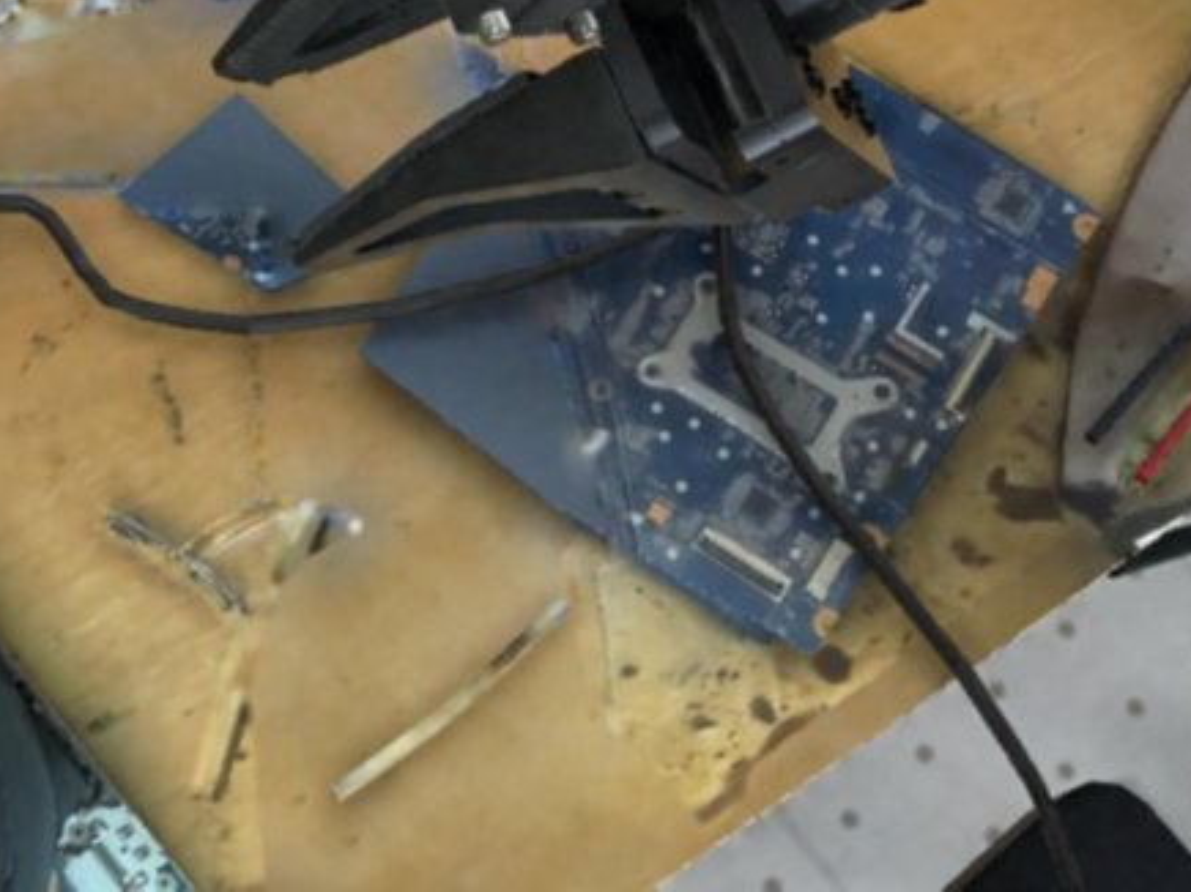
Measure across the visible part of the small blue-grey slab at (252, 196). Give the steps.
True span ≈ 3.8 cm
Opposite edges: (202, 251), (298, 147)
Span in the image = √((298 − 202)² + (251 − 147)²) = 142 px
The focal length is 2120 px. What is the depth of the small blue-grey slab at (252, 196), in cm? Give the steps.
Depth = focal length × true span / span in the image = 2120 × 3.8 / 142 = 56.7 cm
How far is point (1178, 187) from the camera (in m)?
0.583
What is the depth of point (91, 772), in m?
0.484
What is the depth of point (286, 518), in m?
0.524
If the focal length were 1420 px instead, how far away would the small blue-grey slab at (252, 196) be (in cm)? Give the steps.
Depth = focal length × true span / span in the image = 1420 × 3.8 / 142 = 38.0 cm
